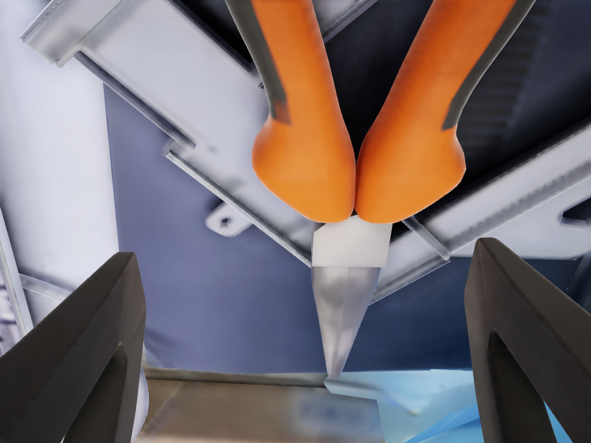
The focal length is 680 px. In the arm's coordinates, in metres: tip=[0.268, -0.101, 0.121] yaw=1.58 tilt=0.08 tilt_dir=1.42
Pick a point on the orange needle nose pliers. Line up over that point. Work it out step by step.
Orange needle nose pliers: pixel (464, 42)
Where the gripper would land: (292, 174)
Error right in the image ≈ 0.029 m
Error up in the image ≈ 0.028 m
Image right, in the arm's axes = (cos(yaw), sin(yaw)) = (cos(1.58), sin(1.58)) = (-0.009, 1.000)
Image up, in the arm's axes = (-sin(yaw), cos(yaw)) = (-1.000, -0.009)
Move = error right × image right + error up × image up = 0.029 × (-0.009, 1.000) + 0.028 × (-1.000, -0.009) = (-0.028, 0.029) m
Target = tip + move = (0.268, -0.101) + (-0.028, 0.029) = (0.240, -0.072) m
Length of the move = √((-0.028)² + 0.029²) = 0.040 m
Lined up before moving (within 0.02 m)? 0.040 ≥ 0.02, so no
